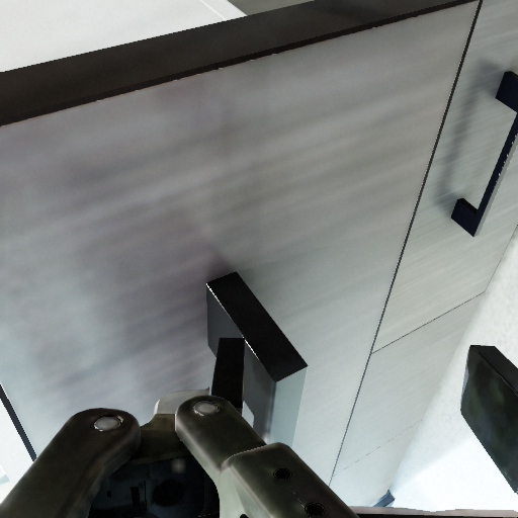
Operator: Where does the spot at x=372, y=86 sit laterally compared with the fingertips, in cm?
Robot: 0.7 to the right
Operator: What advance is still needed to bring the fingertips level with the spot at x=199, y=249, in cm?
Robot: 1.2
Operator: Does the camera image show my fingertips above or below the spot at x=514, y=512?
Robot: above
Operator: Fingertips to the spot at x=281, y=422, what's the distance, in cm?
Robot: 2.9
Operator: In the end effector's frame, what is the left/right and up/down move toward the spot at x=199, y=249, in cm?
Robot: 4.3 to the left / 3.2 up
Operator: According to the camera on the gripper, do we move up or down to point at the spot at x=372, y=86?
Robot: up
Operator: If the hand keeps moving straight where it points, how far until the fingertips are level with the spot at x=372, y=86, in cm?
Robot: 1.9
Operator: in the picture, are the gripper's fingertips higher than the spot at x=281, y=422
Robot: yes
